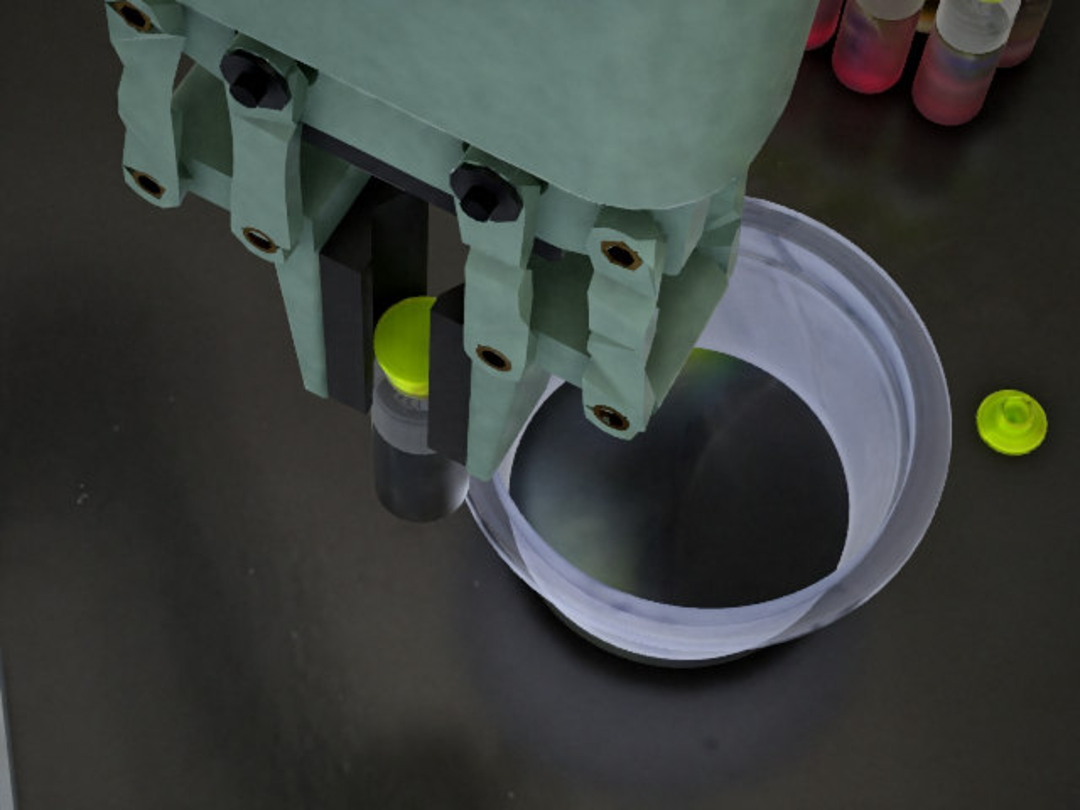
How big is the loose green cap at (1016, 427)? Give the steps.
True span ~ 1.6 cm
Edges: (987, 398), (1036, 447)
Span in pixels = sqrt((1036 - 987)**2 + (447 - 398)**2) = 69 px
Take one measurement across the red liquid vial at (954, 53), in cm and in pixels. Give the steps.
True span ~ 1.7 cm
Edges: (926, 44), (995, 67)
Span in pixels = sqrt((995 - 926)**2 + (67 - 44)**2) = 73 px
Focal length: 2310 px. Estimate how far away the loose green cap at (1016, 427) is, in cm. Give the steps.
Depth = focal length * true span / span in pixels = 2310 * 1.6 / 69 = 53.6 cm
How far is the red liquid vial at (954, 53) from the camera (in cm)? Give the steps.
Depth = focal length * true span / span in pixels = 2310 * 1.7 / 73 = 53.8 cm
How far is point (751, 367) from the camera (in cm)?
53.5
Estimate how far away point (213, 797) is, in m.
0.496
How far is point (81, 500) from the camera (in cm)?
52.5
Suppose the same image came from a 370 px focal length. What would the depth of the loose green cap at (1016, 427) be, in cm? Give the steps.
Depth = focal length * true span / span in pixels = 370 * 1.6 / 69 = 8.6 cm
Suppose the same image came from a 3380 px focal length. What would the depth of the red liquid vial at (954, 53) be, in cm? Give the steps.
Depth = focal length * true span / span in pixels = 3380 * 1.7 / 73 = 78.7 cm
